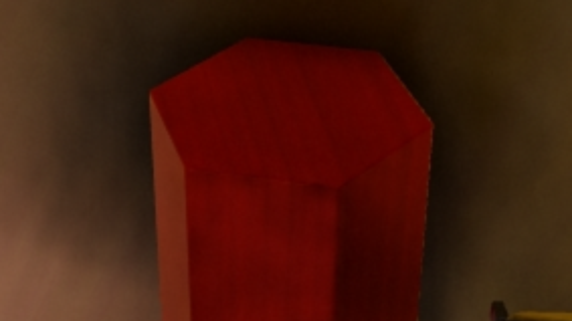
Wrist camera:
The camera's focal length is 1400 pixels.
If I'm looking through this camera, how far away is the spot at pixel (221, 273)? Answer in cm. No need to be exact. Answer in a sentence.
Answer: In this image, the depth of the spot at pixel (221, 273) is roughly 10 cm.
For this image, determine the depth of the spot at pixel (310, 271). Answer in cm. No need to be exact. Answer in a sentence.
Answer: The scene depth at the spot at pixel (310, 271) is 10 cm.
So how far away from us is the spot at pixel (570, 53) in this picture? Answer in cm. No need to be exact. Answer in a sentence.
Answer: The depth of the spot at pixel (570, 53) is 10 cm.
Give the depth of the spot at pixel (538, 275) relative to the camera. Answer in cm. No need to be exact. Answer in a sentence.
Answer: The spot at pixel (538, 275) has a depth from the camera of 12 cm.
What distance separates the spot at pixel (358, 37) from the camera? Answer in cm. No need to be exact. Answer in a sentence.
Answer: The depth of the spot at pixel (358, 37) is 11 cm.
